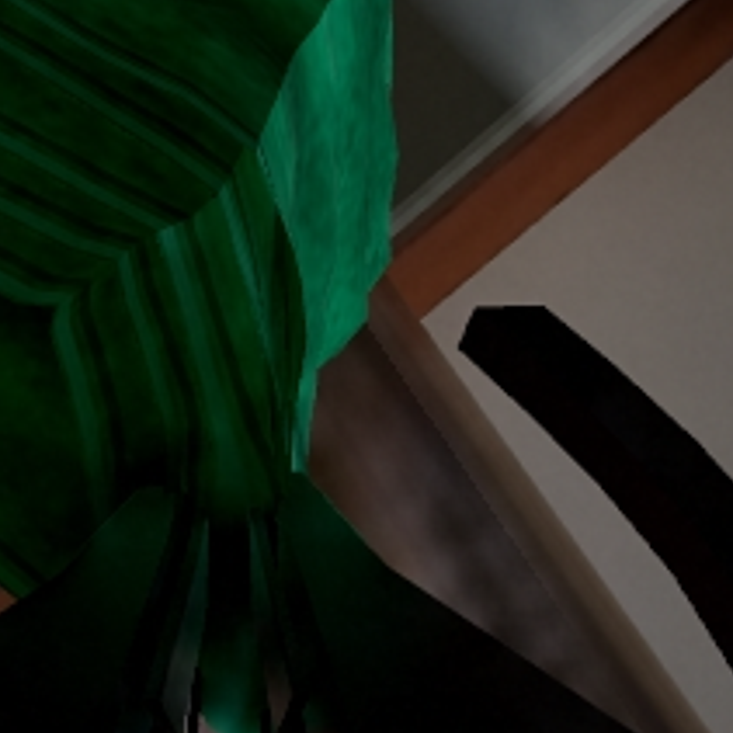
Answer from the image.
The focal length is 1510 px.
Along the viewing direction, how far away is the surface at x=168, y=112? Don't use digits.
one hundred fifty-two millimetres
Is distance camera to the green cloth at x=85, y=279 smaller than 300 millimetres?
yes
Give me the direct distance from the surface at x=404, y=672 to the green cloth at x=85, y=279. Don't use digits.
fifty-five millimetres
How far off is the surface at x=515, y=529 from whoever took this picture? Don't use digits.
three hundred eighty-five millimetres
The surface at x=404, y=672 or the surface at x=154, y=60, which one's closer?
the surface at x=404, y=672
